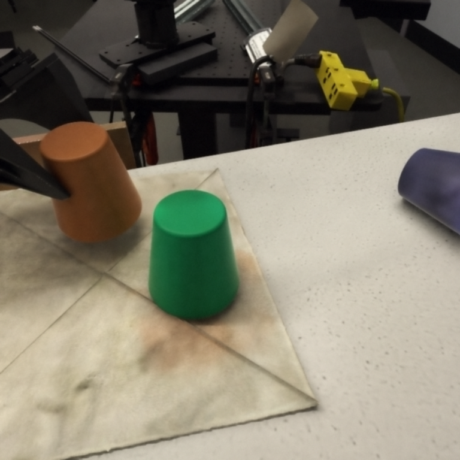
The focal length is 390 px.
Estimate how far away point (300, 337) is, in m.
0.304
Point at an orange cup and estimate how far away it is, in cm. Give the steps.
Pixel: (85, 214)
Edges: (77, 122), (106, 240)
Size in pixels = √((106 - 77)² + (240 - 122)²) = 122 px
Actual size ≈ 10.0 cm
Distance from the camera = focal length · actual size / size in pixels = 390 · 10.0 / 122 = 32.0 cm
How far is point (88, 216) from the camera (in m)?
0.319
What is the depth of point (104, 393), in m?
0.274
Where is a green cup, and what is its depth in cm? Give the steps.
Pixel: (208, 273)
Edges: (193, 190), (193, 319)
Size in pixels = 319 - 190 = 129 px
Actual size ≈ 10.1 cm
Distance from the camera = focal length · actual size / size in pixels = 390 · 10.1 / 129 = 30.5 cm
